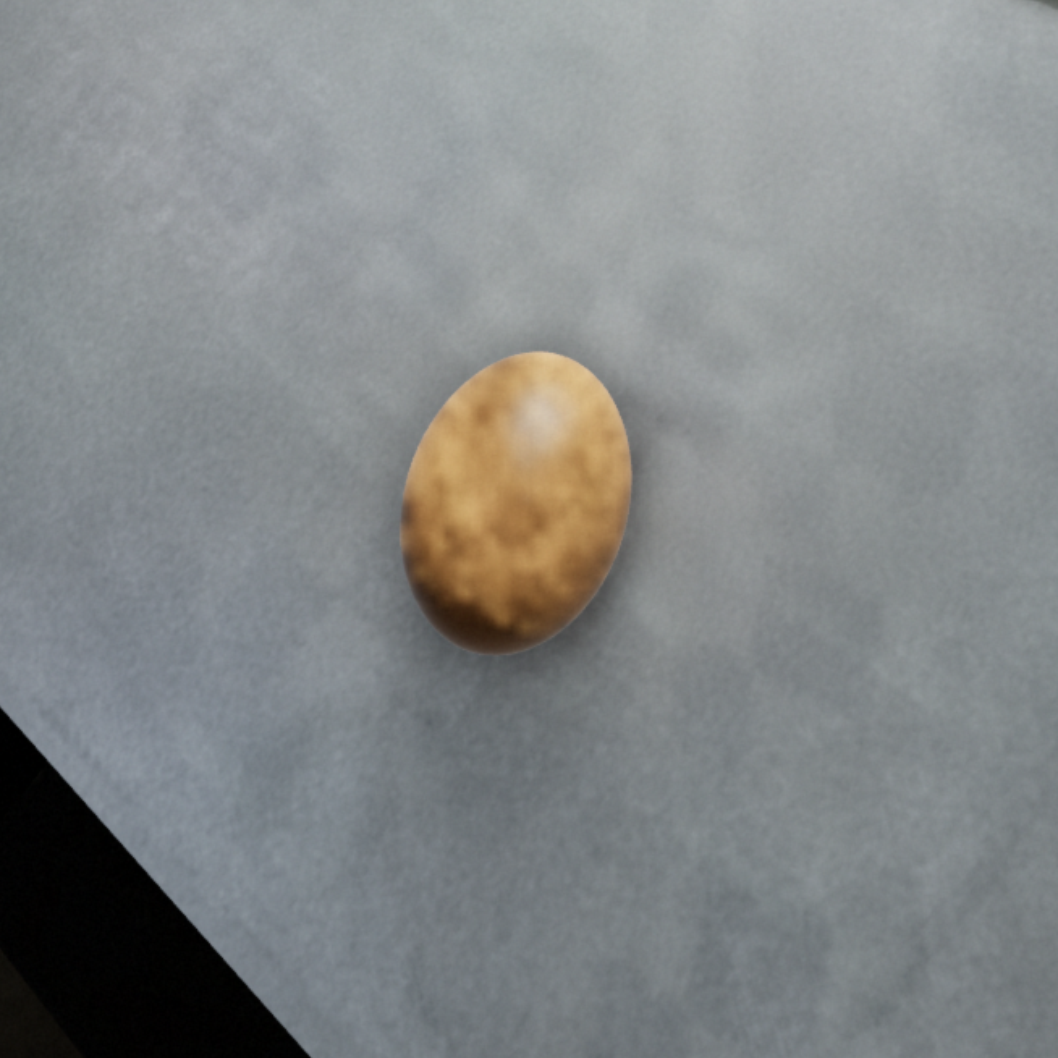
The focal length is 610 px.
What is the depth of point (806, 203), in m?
0.148
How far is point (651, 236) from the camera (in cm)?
15.1
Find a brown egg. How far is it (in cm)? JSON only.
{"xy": [515, 537], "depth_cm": 10.1}
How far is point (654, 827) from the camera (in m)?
0.130
